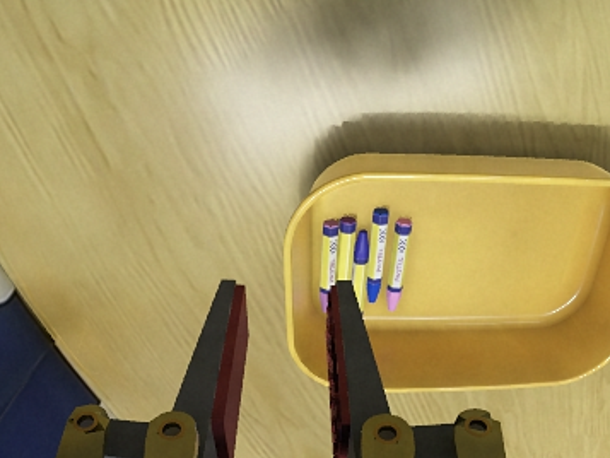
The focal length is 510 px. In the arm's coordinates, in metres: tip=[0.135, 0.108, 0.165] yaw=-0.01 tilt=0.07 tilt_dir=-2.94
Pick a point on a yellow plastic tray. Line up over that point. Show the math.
Yellow plastic tray: pixel (539, 282)
Going straight down, the gripper lands at: (313, 134)
Gap right in the picture ≈ 0.176 m
Gap up in the picture ≈ -0.107 m
Picture right, in the arm's axes = (cos(yaw), sin(yaw)) = (cos(-0.01), sin(-0.01)) = (1.000, -0.010)
Picture up, in the arm's axes = (-sin(yaw), cos(yaw)) = (0.010, 1.000)
Move = gap right × picture right + gap up × picture up = 0.176 × (1.000, -0.010) + (-0.107) × (0.010, 1.000) = (0.175, -0.109) m
New position = tip + move = (0.135, 0.108) + (0.175, -0.109) = (0.310, -0.001) m
Length of the move = √(0.175² + (-0.109)²) = 0.206 m
Already lined up (within 0.02 m)? 0.206 ≥ 0.02, so no
